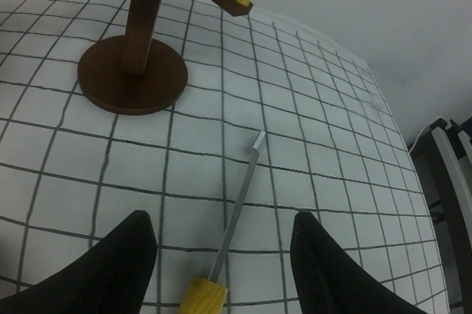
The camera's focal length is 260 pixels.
Looking at this frame, should the TCP go left to align with the brown stand at pixel (128, 62)? -> Yep
Exercise: find the lateral displacement from the fingertips to the spot at pixel (101, 61). -> Left 125 mm
Which way must you shift to be aligned with the spot at pixel (172, 151): left or right? -> Left
